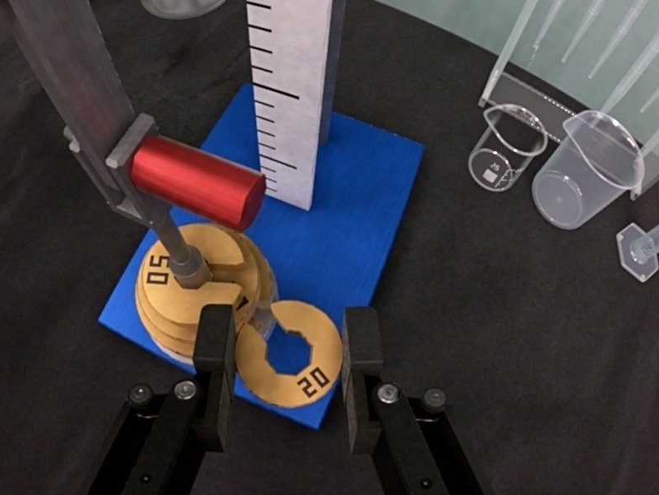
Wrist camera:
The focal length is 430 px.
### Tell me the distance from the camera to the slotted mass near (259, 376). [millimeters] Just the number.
106

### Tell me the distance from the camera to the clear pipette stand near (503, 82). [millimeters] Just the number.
299

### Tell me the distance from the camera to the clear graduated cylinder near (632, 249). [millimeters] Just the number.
259

